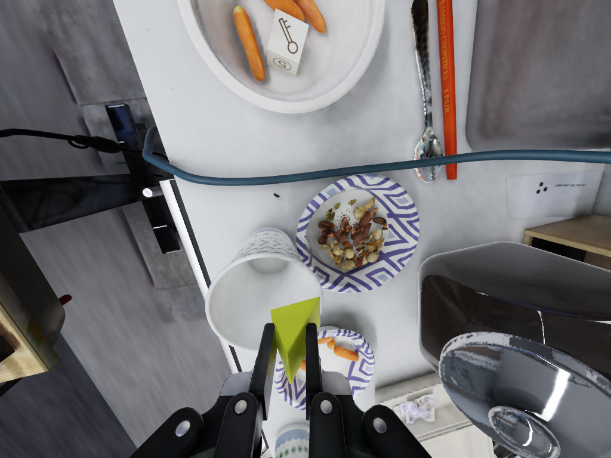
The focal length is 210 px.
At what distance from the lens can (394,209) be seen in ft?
0.83

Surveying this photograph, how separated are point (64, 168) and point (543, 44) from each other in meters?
1.47

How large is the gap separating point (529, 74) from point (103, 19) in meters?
1.33

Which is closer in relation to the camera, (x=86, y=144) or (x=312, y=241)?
(x=312, y=241)

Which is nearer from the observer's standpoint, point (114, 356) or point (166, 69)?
point (166, 69)

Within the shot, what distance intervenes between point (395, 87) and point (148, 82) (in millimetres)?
257

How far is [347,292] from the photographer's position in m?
0.26

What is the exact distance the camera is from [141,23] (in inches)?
7.33

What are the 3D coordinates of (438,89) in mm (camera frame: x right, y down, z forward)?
(156, -164, 244)

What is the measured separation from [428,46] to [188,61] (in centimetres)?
24.8

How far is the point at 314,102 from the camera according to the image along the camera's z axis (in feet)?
0.58

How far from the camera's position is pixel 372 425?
7.1cm

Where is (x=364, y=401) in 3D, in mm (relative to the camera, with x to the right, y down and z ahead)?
(110, 319, 382)

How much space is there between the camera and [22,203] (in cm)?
41.4

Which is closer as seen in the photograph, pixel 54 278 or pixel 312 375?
pixel 312 375

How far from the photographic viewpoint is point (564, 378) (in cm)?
15.1

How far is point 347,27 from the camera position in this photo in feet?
0.63
